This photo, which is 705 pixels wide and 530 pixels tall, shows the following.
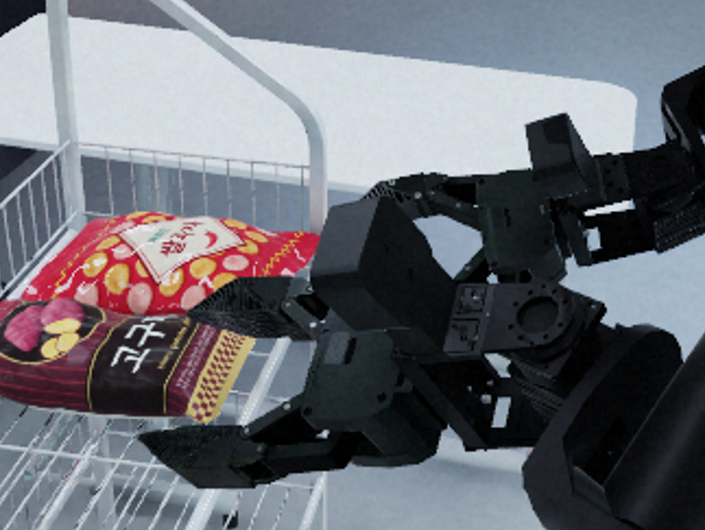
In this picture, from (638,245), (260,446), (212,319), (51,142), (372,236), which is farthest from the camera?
(51,142)

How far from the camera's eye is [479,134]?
2069 mm

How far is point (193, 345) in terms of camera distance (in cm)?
96.5

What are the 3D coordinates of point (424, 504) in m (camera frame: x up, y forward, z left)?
(-0.431, 2.217, -0.129)

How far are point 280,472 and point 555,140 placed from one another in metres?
0.30

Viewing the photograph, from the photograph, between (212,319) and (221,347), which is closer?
(212,319)

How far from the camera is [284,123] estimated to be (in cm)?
207.2

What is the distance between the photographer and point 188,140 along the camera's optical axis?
6.528 ft

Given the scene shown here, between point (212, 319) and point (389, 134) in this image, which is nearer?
point (212, 319)

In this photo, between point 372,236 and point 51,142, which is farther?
point 51,142

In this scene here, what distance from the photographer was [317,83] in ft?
7.36

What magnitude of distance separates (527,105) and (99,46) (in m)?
0.81

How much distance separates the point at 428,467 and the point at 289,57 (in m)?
0.82

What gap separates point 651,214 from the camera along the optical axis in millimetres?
885

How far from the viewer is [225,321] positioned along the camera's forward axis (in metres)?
0.72

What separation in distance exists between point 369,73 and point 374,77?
0.02 m

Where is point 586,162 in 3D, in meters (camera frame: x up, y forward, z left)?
(0.071, 0.845, -0.161)

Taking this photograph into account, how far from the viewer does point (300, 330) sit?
0.70m

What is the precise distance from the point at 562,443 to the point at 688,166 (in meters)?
0.39

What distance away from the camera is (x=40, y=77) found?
2208 mm

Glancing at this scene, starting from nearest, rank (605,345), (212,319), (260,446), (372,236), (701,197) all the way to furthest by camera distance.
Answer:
(372,236) < (605,345) < (260,446) < (212,319) < (701,197)

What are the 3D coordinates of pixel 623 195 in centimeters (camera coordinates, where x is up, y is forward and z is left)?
(4.9, 85.8, -18.9)

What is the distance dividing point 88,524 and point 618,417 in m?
1.73
